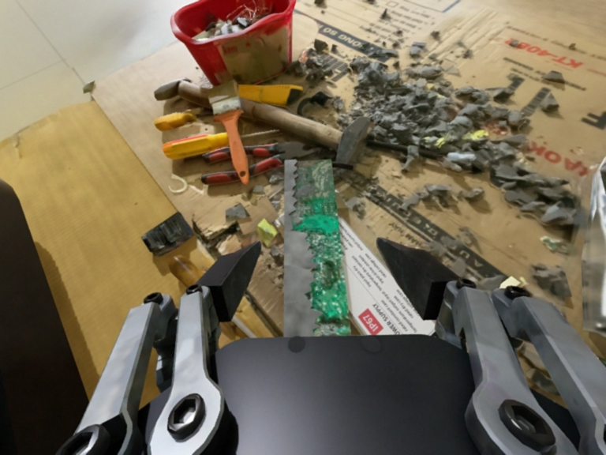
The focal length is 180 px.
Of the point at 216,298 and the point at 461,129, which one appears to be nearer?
the point at 216,298

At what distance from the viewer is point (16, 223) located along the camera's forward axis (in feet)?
0.67

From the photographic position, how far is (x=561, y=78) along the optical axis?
308mm

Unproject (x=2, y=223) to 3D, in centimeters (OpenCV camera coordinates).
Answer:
(-32.7, -0.4, 19.3)

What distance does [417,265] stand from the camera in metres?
0.08

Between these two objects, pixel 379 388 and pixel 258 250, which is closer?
pixel 379 388

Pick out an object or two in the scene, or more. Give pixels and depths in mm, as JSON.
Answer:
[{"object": "green circuit board", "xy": [323, 231], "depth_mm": 200}]

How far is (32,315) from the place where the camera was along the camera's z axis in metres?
0.16

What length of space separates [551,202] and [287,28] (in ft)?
1.55

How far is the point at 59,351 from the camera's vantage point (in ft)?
0.51

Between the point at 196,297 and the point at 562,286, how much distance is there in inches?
13.68

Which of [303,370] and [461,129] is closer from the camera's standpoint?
[303,370]

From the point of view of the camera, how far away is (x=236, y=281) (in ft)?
0.29

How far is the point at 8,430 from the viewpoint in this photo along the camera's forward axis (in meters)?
0.11

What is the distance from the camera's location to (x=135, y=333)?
0.148 feet

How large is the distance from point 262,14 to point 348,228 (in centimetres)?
43.8

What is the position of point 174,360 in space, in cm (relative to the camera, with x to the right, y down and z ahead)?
(-2.8, 2.9, 3.8)

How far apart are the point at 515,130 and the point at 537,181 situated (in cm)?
10.5
